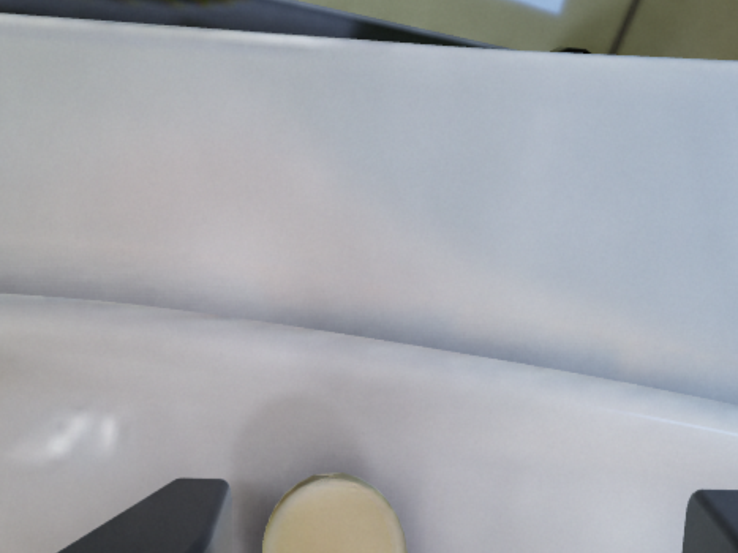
* **depth at the surface at (596, 462):** 15.1 centimeters
* **distance from camera to the wooden stirring stick located at (323, 534):** 13.7 centimeters
* **Distance (the wooden stirring stick located at (323, 534), the surface at (596, 462)):** 3.2 centimeters
* **sensor-to-surface at (13, 370) distance:** 14.6 centimeters
* **estimated depth of the surface at (485, 240):** 15.4 centimeters
* **the surface at (549, 310) distance from viewpoint:** 15.6 centimeters
* **the surface at (681, 386) z distance from camera:** 15.8 centimeters
